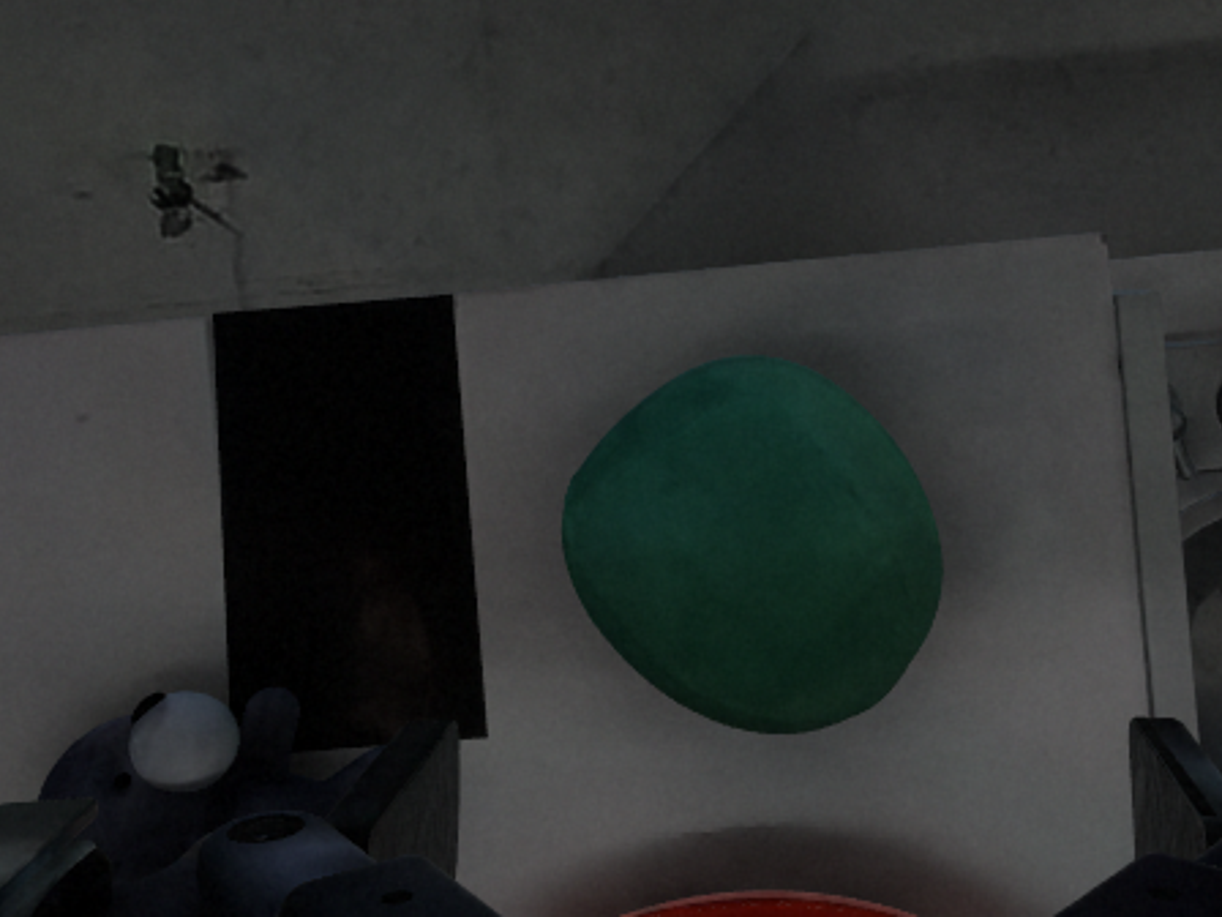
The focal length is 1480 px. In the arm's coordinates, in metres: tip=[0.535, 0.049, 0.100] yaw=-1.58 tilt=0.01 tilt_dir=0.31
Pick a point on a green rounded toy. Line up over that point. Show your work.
Green rounded toy: at (735, 465)
Going straight down, the gripper lands at: (797, 667)
Offset right in the picture ≈ -0.010 m
Offset up in the picture ≈ 0.032 m
Picture right, in the arm's axes = (cos(yaw), sin(yaw)) = (cos(-1.58), sin(-1.58)) = (-0.009, -1.000)
Picture up, in the arm's axes = (-sin(yaw), cos(yaw)) = (1.000, -0.009)
Move = offset right × picture right + offset up × picture up = -0.010 × (-0.009, -1.000) + 0.032 × (1.000, -0.009) = (0.032, 0.010) m
Goal = tip + move = (0.535, 0.049) + (0.032, 0.010) = (0.567, 0.059) m
Length of the move = √(0.032² + 0.010²) = 0.034 m
Already lined up (within 0.02 m)? 0.034 ≥ 0.02, so no
